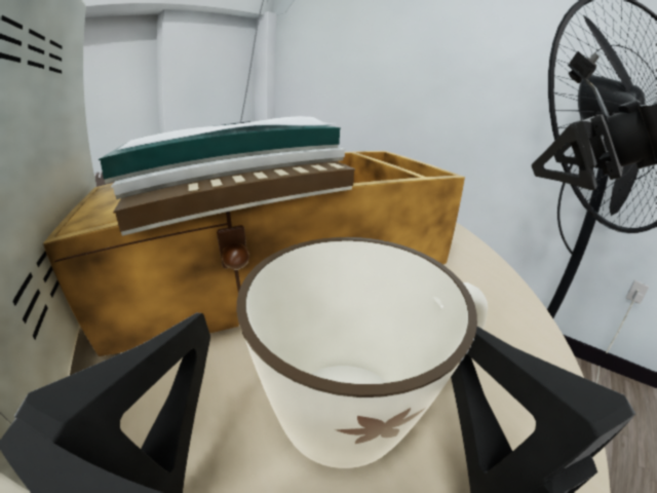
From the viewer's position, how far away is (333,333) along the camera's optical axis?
0.144 m

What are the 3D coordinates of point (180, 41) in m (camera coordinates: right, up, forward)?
(-0.764, 1.055, 1.083)

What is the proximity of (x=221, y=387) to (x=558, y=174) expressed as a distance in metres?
0.351

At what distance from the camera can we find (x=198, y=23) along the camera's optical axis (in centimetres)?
110.5

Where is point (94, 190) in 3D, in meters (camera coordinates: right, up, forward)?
(-0.199, 0.048, 0.186)

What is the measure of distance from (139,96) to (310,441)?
1.637 m

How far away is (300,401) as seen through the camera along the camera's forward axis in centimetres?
6.7

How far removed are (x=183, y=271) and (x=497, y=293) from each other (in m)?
0.249

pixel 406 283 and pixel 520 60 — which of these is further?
pixel 520 60

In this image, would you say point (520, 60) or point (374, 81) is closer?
point (520, 60)

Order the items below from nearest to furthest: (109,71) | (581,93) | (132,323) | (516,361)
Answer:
1. (516,361)
2. (132,323)
3. (581,93)
4. (109,71)

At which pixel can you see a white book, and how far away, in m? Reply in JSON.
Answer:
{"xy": [153, 185], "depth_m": 0.126}

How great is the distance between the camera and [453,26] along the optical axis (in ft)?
2.789

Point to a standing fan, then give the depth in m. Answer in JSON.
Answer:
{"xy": [628, 178], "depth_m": 0.476}

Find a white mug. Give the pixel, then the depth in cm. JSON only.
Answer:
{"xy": [323, 320], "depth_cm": 13.9}

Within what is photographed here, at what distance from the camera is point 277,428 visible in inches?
4.87

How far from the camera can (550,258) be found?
37.50 inches

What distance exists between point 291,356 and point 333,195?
0.323ft

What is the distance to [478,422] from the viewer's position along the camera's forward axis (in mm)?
80

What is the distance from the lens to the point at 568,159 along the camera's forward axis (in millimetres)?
284
